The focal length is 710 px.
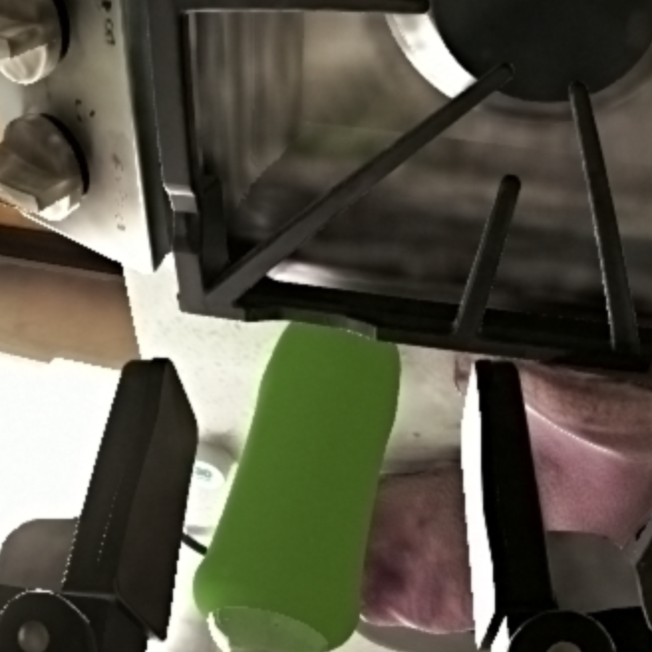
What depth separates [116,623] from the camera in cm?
8.3

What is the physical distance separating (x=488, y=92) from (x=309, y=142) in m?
0.124

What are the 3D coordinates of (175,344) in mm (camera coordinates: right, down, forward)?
(-85, 12, 398)

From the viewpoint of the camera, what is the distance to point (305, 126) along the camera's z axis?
12.80 inches

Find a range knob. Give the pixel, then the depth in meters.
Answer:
[56,160], 0.287 meters

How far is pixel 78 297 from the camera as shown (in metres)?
1.470

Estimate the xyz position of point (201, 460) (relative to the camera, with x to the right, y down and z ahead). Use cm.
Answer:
(-7.8, 8.5, 44.1)

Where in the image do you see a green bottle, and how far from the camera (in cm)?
(271, 573), 24.0 cm

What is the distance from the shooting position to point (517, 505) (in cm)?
8.3

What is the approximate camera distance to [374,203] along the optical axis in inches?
13.03

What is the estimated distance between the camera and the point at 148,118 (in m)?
0.278

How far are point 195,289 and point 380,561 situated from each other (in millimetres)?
211

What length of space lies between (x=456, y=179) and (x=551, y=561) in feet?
0.875

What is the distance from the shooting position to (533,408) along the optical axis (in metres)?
0.307

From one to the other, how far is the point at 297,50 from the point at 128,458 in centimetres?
25.2

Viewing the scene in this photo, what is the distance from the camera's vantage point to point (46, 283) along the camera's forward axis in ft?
4.927
